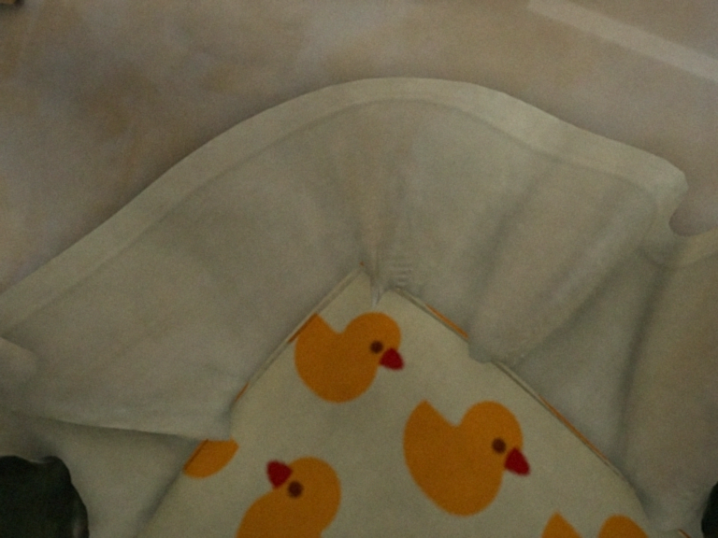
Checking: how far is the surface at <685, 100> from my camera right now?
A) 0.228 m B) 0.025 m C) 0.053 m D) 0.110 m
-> D) 0.110 m
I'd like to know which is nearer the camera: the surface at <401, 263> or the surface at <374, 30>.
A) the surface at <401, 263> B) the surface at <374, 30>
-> A) the surface at <401, 263>
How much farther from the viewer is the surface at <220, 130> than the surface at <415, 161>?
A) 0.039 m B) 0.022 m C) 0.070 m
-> A) 0.039 m
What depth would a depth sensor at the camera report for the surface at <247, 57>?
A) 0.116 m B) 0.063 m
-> A) 0.116 m
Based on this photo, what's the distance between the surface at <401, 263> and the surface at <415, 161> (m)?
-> 0.015 m
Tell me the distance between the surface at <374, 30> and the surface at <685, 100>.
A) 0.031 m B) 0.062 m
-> B) 0.062 m
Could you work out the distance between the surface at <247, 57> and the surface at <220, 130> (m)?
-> 0.016 m
